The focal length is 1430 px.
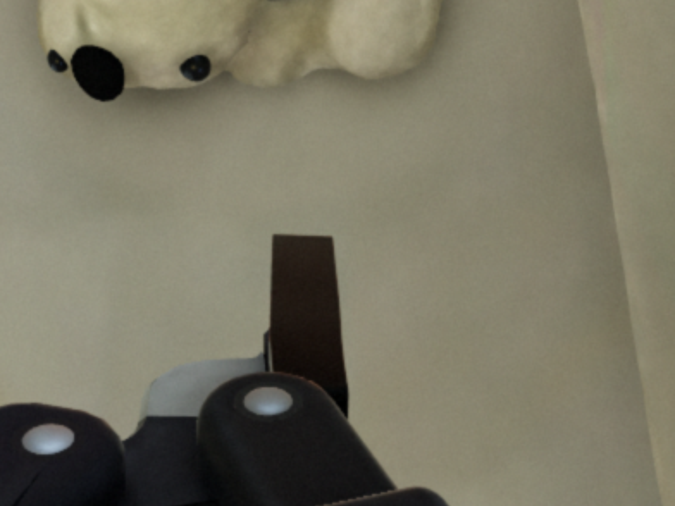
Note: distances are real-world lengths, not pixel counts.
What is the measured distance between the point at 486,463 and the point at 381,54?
102 mm

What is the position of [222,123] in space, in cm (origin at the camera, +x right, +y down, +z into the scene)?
(-2.9, -3.3, 36.5)

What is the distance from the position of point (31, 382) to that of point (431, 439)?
0.366 feet

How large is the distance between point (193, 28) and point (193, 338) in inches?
3.15

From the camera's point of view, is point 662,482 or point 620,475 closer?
point 662,482

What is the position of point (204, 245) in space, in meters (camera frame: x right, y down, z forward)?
(-0.034, -0.002, 0.368)

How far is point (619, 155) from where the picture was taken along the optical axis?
0.243 m

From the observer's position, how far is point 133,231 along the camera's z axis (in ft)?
1.226

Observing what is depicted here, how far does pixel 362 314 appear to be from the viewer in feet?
1.161

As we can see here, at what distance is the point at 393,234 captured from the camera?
0.351m

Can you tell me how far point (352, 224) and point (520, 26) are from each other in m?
0.063

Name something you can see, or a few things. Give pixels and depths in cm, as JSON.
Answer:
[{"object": "cream plush bear", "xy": [371, 14], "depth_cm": 33.9}]

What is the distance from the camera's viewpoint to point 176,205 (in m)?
0.370

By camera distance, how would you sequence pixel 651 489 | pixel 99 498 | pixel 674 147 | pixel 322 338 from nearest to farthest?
1. pixel 99 498
2. pixel 322 338
3. pixel 674 147
4. pixel 651 489

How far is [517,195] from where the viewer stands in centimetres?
34.0

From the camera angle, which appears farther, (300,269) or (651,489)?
(651,489)

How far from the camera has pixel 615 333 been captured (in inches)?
13.11

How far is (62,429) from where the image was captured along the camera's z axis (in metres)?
0.116
